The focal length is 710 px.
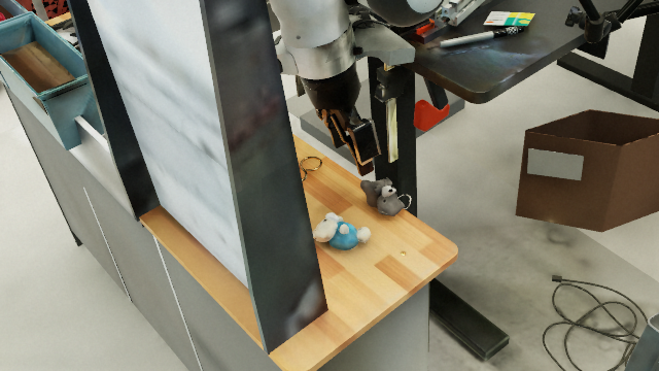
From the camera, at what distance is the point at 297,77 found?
1376 mm

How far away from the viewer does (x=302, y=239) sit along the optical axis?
2.644 ft

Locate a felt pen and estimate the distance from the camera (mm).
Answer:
[478, 36], 1105 mm

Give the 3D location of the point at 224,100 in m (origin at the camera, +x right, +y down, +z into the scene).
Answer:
(-0.093, -0.076, 0.634)

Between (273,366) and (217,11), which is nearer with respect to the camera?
(217,11)

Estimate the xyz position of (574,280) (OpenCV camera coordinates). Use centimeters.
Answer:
(56.4, 22.0, 164.4)

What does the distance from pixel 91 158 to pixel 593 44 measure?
82.2 centimetres

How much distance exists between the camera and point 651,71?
205.6cm

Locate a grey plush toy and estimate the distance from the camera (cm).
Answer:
(384, 194), 101.6 cm

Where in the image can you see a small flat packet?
(524, 18)

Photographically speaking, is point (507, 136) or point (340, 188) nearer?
point (340, 188)

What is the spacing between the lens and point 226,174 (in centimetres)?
78.8

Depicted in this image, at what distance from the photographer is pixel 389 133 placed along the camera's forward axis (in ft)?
3.96

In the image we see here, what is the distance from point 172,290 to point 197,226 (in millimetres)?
270

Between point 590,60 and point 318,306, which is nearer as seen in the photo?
point 318,306

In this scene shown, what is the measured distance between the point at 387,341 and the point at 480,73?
41.7 cm

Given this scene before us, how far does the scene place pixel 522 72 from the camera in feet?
3.44

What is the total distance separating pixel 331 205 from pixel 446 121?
1.16 meters

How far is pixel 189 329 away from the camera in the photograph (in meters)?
1.26

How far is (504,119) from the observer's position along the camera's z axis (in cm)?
213.1
